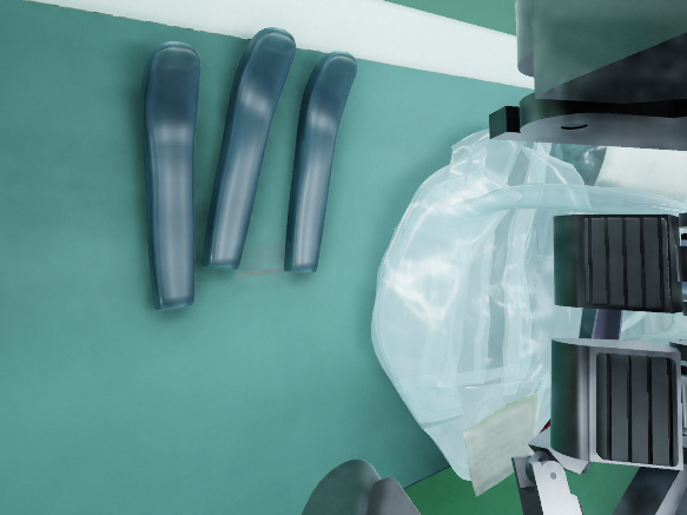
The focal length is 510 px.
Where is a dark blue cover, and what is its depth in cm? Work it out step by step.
Position in the image: (167, 202)
Opposite edges: (164, 309), (172, 41)
Size in the image = sqrt((172 - 164)**2 + (309 - 41)**2) = 268 px
Actual size ~ 12.7 cm
Depth = focal length * actual size / size in the image = 510 * 12.7 / 268 = 24.2 cm
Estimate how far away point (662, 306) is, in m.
0.115
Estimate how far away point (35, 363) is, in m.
0.226
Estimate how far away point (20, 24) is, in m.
0.218
